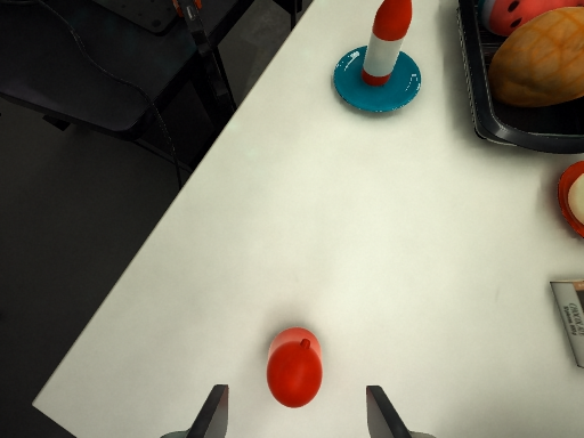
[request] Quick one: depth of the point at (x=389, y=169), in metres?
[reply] 0.255 metres
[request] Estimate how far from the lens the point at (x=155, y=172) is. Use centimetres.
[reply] 108.3 centimetres
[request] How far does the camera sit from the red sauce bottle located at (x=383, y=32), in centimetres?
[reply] 21.8 centimetres
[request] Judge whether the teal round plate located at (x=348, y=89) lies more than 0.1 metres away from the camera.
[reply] yes
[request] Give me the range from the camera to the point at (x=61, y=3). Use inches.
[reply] 11.9 inches
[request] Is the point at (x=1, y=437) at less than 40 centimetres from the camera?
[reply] no
